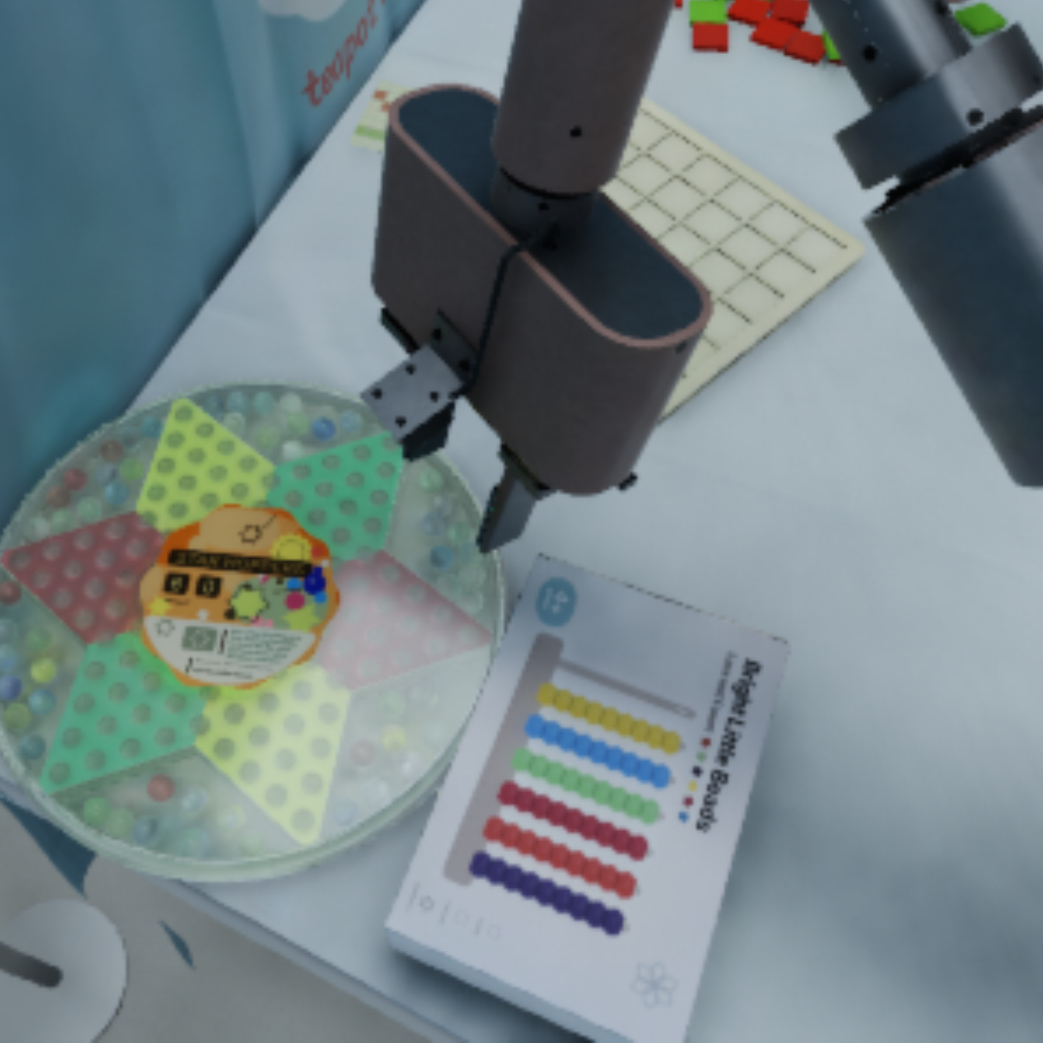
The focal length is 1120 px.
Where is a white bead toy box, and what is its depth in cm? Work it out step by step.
Location: (582, 778)
Endpoints: (525, 1008), (670, 598)
Size in the image = sqrt((670 - 525)^2 + (1008 - 598)^2) = 435 px
Real size: about 19.2 cm
Distance = focal length * real size / size in the image = 1120 * 19.2 / 435 = 49.4 cm
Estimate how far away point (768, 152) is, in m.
0.756
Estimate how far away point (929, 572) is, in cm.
59.7
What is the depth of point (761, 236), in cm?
71.2
